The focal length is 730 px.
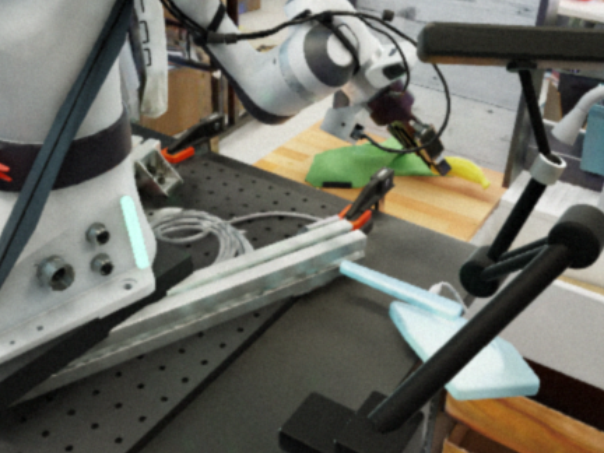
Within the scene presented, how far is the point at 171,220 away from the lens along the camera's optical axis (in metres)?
0.81

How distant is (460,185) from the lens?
121.3 cm

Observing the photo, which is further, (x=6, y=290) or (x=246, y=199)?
(x=246, y=199)

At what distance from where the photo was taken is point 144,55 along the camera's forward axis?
2.02 m

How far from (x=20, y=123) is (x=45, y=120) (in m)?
0.02

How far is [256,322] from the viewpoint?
2.271ft

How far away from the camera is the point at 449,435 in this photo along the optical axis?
4.333 ft

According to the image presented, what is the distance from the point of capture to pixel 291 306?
73.2cm

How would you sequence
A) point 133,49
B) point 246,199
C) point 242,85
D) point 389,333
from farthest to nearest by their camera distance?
point 133,49 > point 242,85 > point 246,199 > point 389,333

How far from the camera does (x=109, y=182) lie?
0.59 m

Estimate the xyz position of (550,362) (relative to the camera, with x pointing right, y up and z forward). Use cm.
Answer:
(36.9, -20.2, 107.7)

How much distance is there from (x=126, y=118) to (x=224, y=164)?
1.229ft

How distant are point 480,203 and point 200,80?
166.6cm

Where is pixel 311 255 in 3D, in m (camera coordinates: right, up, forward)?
(0.009, -0.028, 0.716)

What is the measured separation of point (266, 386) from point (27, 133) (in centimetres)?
28.4

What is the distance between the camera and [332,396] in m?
0.63

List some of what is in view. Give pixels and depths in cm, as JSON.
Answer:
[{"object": "yellow banana", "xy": [463, 167], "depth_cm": 114.5}]

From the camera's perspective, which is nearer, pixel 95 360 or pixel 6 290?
pixel 6 290
